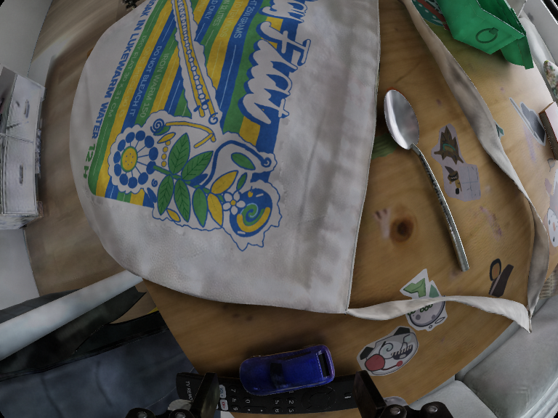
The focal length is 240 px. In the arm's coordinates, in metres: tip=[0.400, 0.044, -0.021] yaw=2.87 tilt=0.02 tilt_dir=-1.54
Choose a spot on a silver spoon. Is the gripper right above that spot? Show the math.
Silver spoon: at (407, 127)
Where the gripper would land: (286, 367)
Offset right in the picture: about 0.098 m
Offset up in the picture: about 0.174 m
Picture right, in the arm's axes = (cos(yaw), sin(yaw)) = (cos(2.87), sin(2.87)) = (-0.963, 0.268)
Picture up, in the arm's axes = (-sin(yaw), cos(yaw)) = (-0.268, -0.963)
Move = offset right * picture right + offset up * picture up = 0.098 * (-0.963, 0.268) + 0.174 * (-0.268, -0.963) = (-0.141, -0.141) m
Target = tip + move = (0.400, 0.044) + (-0.141, -0.141) = (0.259, -0.097) m
Distance to move = sqrt((-0.141)^2 + (-0.141)^2) = 0.199 m
Lined up (within 0.02 m)? 0.199 >= 0.02, so no
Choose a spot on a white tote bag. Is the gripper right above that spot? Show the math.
White tote bag: at (173, 154)
Where the gripper would land: (286, 367)
Offset right in the picture: about -0.083 m
Offset up in the picture: about 0.148 m
Picture right, in the arm's axes = (cos(yaw), sin(yaw)) = (cos(2.87), sin(2.87)) = (-0.963, 0.268)
Picture up, in the arm's axes = (-sin(yaw), cos(yaw)) = (-0.268, -0.963)
Move = offset right * picture right + offset up * picture up = -0.083 * (-0.963, 0.268) + 0.148 * (-0.268, -0.963) = (0.040, -0.165) m
Target = tip + move = (0.400, 0.044) + (0.040, -0.165) = (0.440, -0.121) m
Distance to move = sqrt(0.040^2 + (-0.165)^2) = 0.170 m
Lined up (within 0.02 m)? 0.170 >= 0.02, so no
